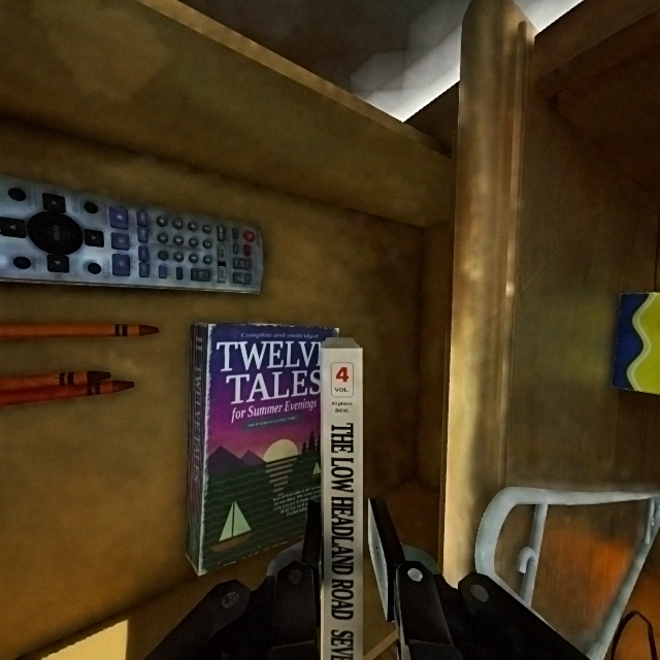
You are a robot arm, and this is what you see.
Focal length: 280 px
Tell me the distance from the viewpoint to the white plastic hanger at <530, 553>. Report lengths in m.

Estimated at 0.139 m.

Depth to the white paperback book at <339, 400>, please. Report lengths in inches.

The depth is 4.3 in.

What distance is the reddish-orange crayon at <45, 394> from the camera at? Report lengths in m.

It's roughly 0.160 m from the lens.

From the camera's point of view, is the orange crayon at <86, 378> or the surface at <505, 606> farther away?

That's the orange crayon at <86, 378>.

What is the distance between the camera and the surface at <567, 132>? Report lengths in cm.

The depth is 15.0 cm.

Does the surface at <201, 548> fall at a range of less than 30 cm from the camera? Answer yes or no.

Yes.

